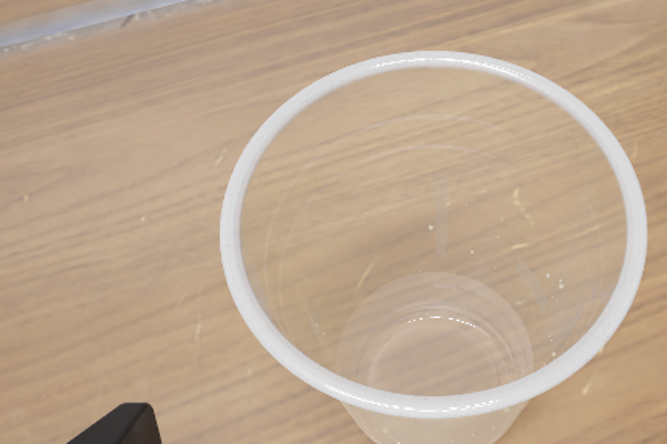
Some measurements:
* **planar gripper move to the spot at pixel (552,429):** Right: 42 mm, then down: 104 mm
* **finger-to-empty clear plastic cup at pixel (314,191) gap:** 103 mm
* **jaw tips to the spot at pixel (552,429) forward along the gripper's pointing direction:** 114 mm
* **lateral correction for the spot at pixel (100,278):** Left: 136 mm
* **forward end effector travel left to the spot at pixel (100,278):** 166 mm
